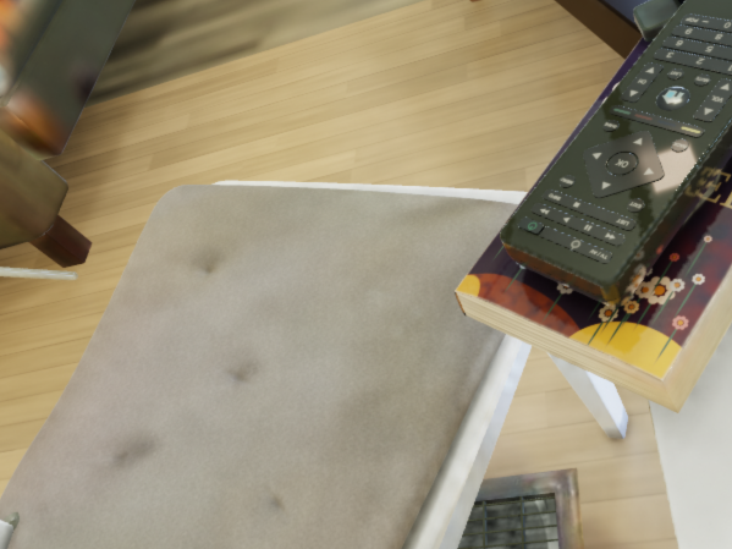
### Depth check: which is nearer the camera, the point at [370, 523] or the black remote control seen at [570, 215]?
the black remote control seen at [570, 215]

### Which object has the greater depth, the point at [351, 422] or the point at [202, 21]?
the point at [202, 21]

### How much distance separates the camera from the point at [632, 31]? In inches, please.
about 41.4 inches

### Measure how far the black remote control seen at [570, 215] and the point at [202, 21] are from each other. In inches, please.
about 79.5 inches

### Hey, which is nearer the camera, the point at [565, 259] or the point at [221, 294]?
the point at [565, 259]

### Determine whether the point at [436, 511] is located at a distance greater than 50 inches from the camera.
no

